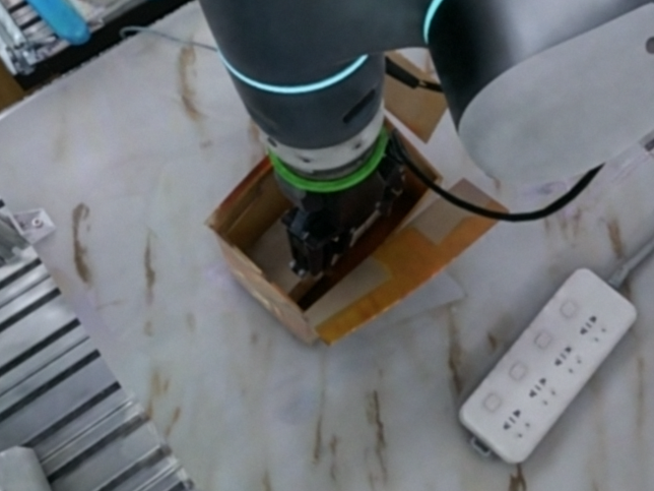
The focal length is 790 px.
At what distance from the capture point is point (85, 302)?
0.842 metres

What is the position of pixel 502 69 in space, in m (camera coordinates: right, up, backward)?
(0.075, 0.075, -0.332)

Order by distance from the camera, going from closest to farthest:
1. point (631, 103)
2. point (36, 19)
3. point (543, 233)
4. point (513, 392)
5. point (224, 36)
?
point (631, 103), point (224, 36), point (513, 392), point (543, 233), point (36, 19)

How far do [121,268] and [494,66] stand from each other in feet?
1.965

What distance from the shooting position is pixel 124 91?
0.914 metres

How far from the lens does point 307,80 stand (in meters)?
0.444

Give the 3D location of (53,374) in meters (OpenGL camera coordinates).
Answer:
(-0.274, -0.130, -0.821)

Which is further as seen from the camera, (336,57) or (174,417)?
(174,417)

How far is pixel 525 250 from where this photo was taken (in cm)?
84.2

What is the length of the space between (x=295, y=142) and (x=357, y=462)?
39.3cm

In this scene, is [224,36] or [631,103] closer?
[631,103]

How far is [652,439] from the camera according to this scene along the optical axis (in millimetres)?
778

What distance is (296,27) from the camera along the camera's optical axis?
1.311 feet

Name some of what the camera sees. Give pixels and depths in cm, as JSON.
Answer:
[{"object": "adapter", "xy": [9, 472], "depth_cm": 75.9}, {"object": "white power strip", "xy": [546, 385], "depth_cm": 77.0}]

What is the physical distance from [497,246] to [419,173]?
0.375 metres

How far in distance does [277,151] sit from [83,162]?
413 mm

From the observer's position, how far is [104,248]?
0.859 metres

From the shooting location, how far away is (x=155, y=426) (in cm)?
80.1
